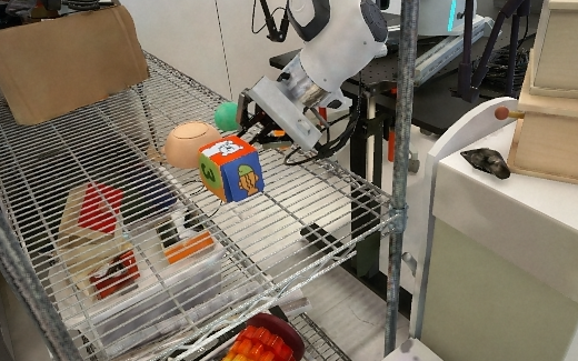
### I'd like the distance from the camera to the wooden box near 550,126. Tell me briefly.
Somewhere near 21.5 inches.

### Which is farther from the spot the photo was taken from, the cardboard box near 81,50 or the colourful fabric cube near 237,168? Answer in a sentence.
The cardboard box is further.

### Which has the larger depth value, the spot at pixel 349,134 or the spot at pixel 40,49? Tell me briefly.
The spot at pixel 40,49, by depth.

### how far away is the spot at pixel 441,158 from the camera in this shot
Tell me briefly.
Roughly 25.5 inches.

### How far back from the lens is the spot at pixel 386,334? Answer in a sentence.
The depth is 35.7 inches.

### distance from camera to the spot at pixel 367,9? Answer in a sentence.
The depth is 26.3 inches.

